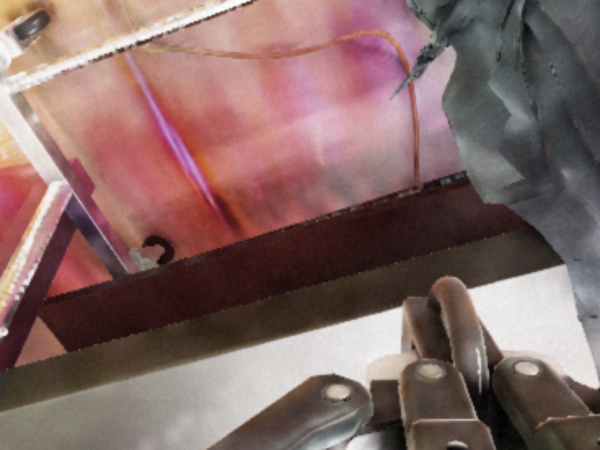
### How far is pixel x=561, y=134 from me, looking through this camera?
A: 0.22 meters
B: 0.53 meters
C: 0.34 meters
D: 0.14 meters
B

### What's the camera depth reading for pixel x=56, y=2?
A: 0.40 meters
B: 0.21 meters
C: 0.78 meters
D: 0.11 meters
C

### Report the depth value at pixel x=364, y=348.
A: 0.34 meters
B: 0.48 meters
B

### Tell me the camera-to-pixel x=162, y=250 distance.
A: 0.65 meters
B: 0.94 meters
B

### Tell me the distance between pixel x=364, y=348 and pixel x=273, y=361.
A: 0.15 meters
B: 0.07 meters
B

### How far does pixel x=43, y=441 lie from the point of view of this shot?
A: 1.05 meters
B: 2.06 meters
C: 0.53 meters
C

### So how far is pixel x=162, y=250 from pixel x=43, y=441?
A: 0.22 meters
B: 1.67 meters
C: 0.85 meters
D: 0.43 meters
D

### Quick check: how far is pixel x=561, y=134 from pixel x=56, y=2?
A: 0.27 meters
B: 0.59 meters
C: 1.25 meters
B

